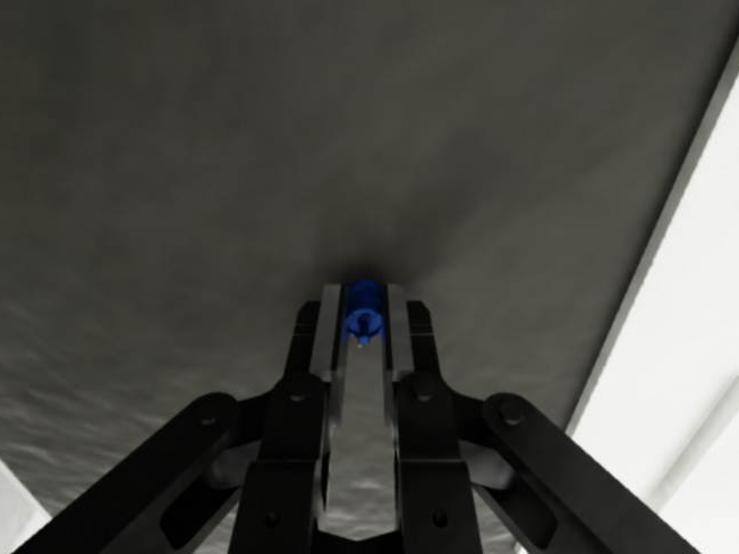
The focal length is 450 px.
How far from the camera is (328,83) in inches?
4.43

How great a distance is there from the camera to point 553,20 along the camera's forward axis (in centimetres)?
10.3

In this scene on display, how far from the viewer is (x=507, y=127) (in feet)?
0.387

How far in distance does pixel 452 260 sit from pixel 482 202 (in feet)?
0.071

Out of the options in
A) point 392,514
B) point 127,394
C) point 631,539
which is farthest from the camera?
point 392,514

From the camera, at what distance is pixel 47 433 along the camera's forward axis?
0.668ft

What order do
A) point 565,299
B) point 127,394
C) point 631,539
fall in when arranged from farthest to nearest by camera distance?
point 127,394 > point 565,299 > point 631,539

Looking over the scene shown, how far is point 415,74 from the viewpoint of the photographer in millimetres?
111

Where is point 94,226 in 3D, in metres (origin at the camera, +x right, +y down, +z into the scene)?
(-0.085, -0.016, 0.139)

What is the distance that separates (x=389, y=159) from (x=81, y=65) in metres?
0.081

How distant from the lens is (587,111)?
0.115 metres

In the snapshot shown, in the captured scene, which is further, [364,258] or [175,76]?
[364,258]

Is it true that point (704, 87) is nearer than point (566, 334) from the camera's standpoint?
Yes

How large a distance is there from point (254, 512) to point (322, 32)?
10.2cm

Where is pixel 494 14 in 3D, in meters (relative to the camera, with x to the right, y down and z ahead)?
(0.029, -0.061, 0.103)

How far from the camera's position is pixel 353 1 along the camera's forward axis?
102 mm

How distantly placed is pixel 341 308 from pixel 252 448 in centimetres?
4.3

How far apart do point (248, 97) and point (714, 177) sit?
4.94 inches

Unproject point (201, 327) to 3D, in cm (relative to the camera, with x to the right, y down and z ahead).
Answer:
(-6.1, 1.9, 16.3)

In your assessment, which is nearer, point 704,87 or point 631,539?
point 631,539

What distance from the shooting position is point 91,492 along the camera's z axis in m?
0.082

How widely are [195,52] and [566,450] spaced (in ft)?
0.401

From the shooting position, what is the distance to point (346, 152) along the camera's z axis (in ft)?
0.404
